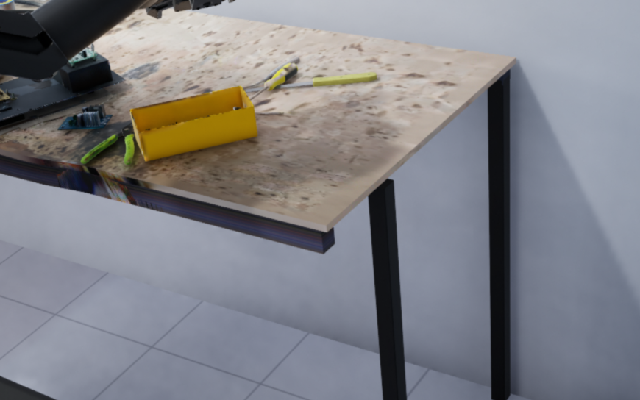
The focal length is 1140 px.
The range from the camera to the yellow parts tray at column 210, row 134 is 175cm.
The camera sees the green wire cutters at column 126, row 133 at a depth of 182cm.
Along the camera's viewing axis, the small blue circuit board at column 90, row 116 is 187cm out.
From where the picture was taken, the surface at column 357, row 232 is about 236cm away.
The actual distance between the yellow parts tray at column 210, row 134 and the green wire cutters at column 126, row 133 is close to 16cm.
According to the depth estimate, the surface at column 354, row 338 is 251cm from the camera.
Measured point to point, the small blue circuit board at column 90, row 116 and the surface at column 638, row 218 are 95cm apart.
